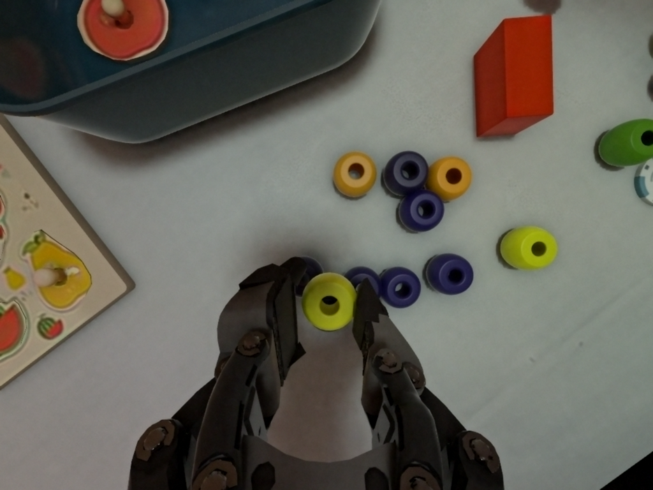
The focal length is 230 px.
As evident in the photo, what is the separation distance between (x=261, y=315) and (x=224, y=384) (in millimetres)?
24

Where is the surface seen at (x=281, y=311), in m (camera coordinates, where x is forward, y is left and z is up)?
(0.094, 0.019, -0.027)

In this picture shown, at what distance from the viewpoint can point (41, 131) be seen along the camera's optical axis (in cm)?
17.5

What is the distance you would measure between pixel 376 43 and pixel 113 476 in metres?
0.403

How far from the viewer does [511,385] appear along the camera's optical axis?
0.181 meters

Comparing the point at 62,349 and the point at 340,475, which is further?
the point at 62,349

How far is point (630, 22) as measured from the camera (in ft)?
0.547

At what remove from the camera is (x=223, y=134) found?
0.569 feet

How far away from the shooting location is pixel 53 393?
0.185 meters

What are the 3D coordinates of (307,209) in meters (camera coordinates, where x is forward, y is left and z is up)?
(0.176, 0.015, 0.027)

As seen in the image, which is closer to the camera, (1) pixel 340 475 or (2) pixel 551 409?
(1) pixel 340 475

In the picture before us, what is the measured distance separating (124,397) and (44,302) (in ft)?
0.313

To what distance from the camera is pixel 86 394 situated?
18.5 cm

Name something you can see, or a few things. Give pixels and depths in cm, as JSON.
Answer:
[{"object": "dark purple bead", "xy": [407, 157], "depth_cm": 15.4}, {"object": "red block", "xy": [507, 101], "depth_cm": 14.1}, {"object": "wooden fruit puzzle board", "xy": [39, 194], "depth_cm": 16.9}, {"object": "yellow bead", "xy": [338, 284], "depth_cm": 11.6}, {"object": "orange bead", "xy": [345, 182], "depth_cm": 15.6}]

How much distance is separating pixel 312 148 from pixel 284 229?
6.5 cm

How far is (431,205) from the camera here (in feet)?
0.516

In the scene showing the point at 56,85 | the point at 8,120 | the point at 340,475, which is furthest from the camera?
the point at 8,120

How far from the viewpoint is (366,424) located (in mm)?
184
